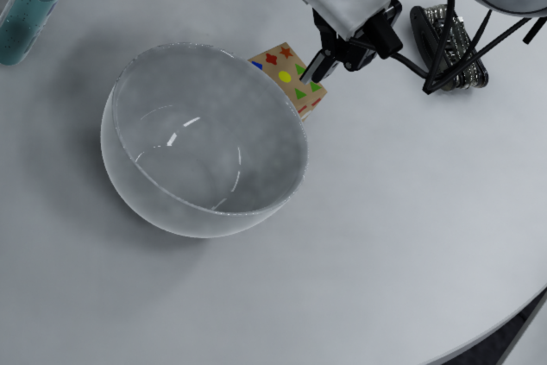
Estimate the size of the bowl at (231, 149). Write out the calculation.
Actual span ≈ 14.9 cm
Edge pixels: (125, 67), (271, 213)
Apparent span = √((271 − 125)² + (213 − 67)²) = 206 px
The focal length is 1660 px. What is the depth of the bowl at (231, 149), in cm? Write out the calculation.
Depth = focal length × actual span ÷ apparent span = 1660 × 14.9 ÷ 206 = 120.1 cm
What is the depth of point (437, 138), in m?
1.426
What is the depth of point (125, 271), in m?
1.178
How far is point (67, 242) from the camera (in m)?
1.168
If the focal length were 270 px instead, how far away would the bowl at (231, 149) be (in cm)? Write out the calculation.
Depth = focal length × actual span ÷ apparent span = 270 × 14.9 ÷ 206 = 19.5 cm
